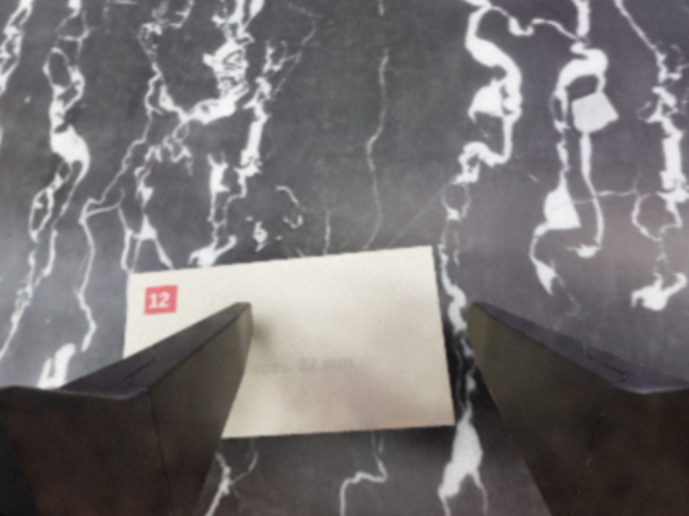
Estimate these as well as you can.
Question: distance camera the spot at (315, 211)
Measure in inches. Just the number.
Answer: 6.7

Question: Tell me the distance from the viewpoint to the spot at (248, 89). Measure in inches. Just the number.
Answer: 7.5

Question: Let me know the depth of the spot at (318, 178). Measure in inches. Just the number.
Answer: 6.8

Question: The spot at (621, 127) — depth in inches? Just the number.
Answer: 6.4

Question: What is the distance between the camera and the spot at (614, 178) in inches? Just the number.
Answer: 6.2

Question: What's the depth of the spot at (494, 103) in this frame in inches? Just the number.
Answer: 6.8

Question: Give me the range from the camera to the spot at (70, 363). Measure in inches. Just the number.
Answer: 6.6

